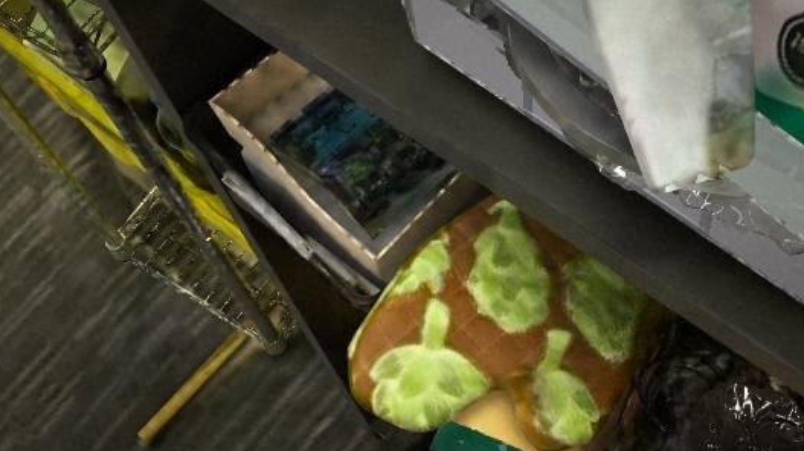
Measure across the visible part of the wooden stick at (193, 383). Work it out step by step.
Physical size ~ 21.0 cm
Opposite edges: (142, 438), (242, 332)
Size in the image = sqrt((242 - 142)**2 + (438 - 332)**2) = 146 px
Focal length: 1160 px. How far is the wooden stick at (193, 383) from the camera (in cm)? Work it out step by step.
Depth = focal length * physical size / size in the image = 1160 * 21.0 / 146 = 166.8 cm
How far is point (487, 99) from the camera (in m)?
0.59
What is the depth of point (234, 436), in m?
1.70
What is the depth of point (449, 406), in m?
0.76
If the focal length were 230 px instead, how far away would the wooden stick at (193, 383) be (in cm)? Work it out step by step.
Depth = focal length * physical size / size in the image = 230 * 21.0 / 146 = 33.1 cm
